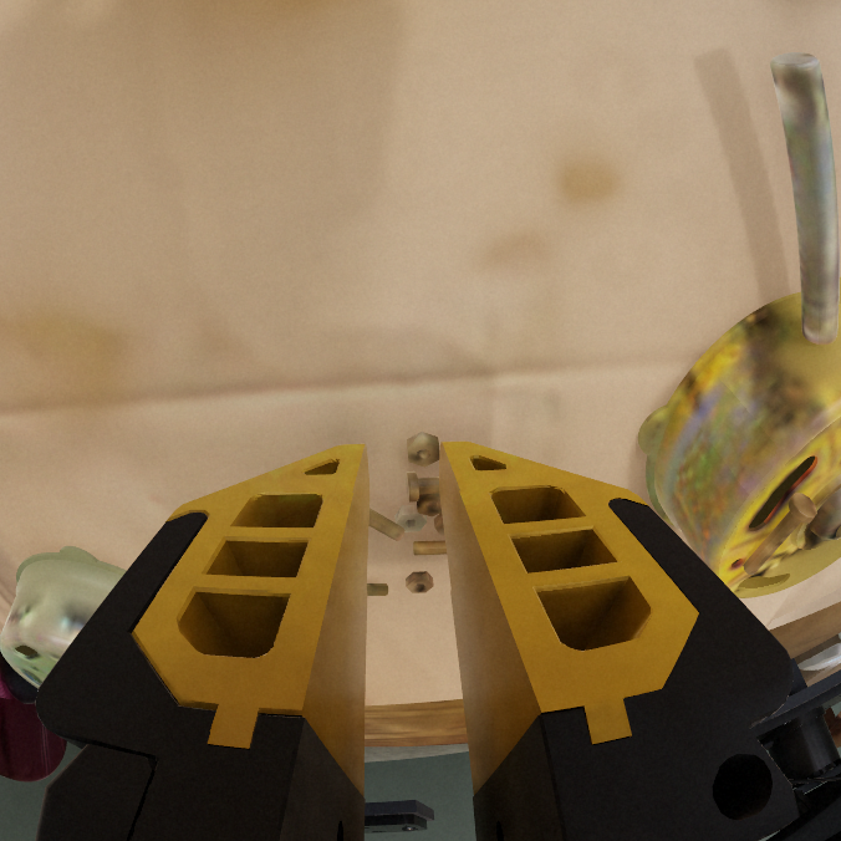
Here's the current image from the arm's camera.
Is the spot at pixel x=397, y=97 less than 30 millimeters from where the fingers end?
No
what's the side-to-side gap from the fingers to the spot at pixel x=116, y=72
In mm, please.
left by 46
The distance from the gripper fingertips to the spot at pixel x=202, y=239 is what (mm)? Number only.
55
From the fingertips, how far forward (along the gripper axis) is the spot at pixel x=116, y=72 (mm)? Number only.
17
